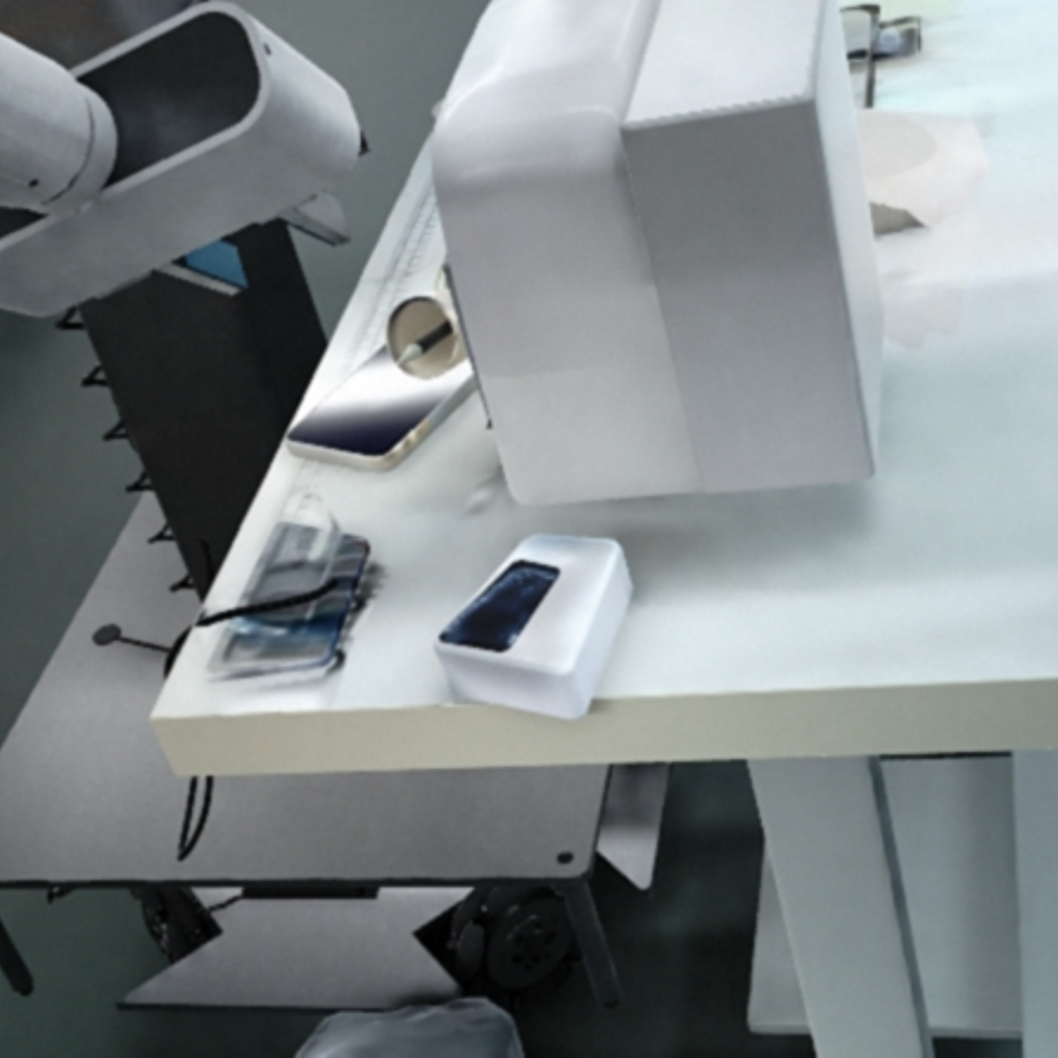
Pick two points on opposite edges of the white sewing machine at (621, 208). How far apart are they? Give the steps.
Actual size ≈ 19.2 cm
Edge pixels: (439, 216), (868, 198)
Apparent size = sqrt((868 - 439)^2 + (216 - 198)^2) = 429 px
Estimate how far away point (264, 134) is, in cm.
62.1
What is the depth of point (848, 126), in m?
0.80
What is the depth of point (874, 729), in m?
0.74
